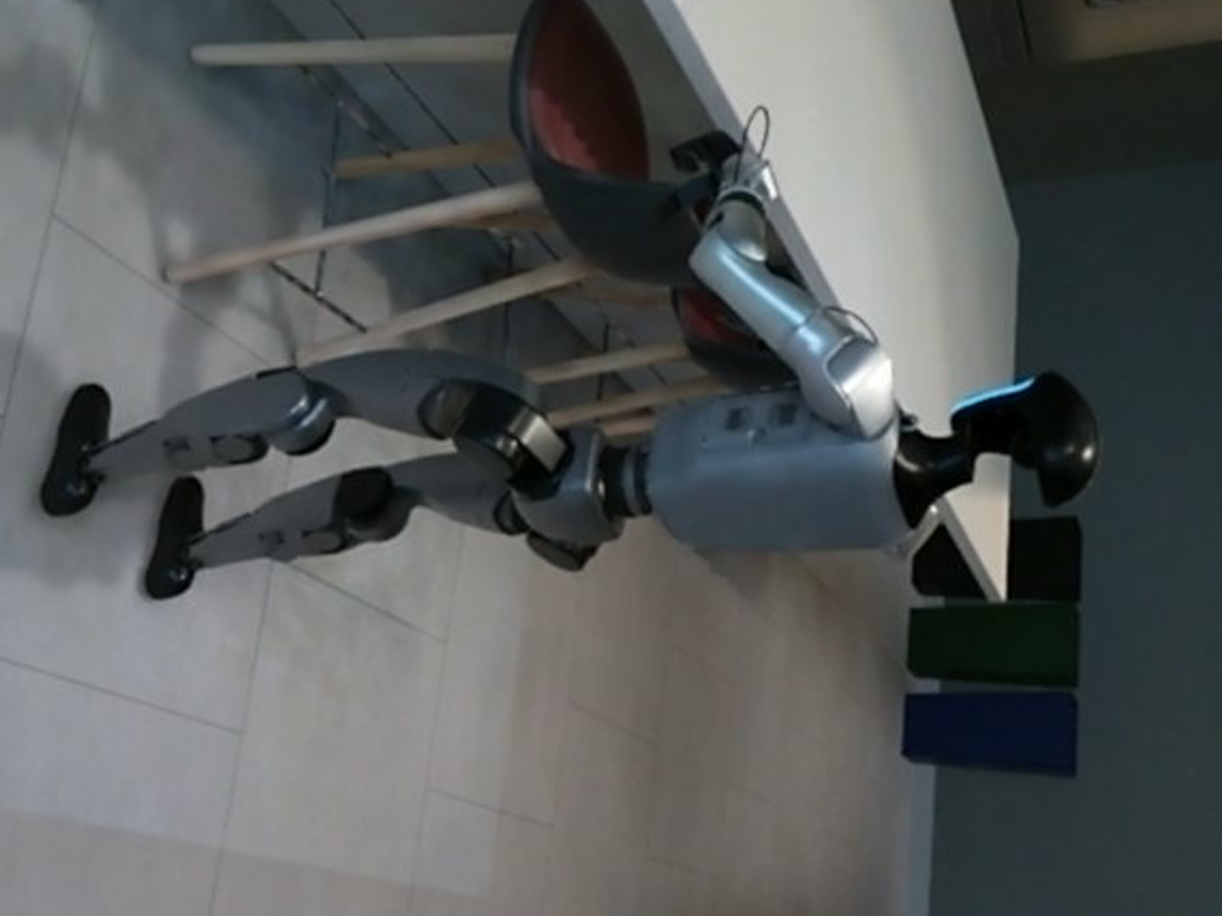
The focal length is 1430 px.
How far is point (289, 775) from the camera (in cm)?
241.6
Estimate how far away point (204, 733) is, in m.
2.218
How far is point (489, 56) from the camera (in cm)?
200.9
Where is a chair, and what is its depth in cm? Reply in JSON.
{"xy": [563, 148], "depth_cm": 193.2}
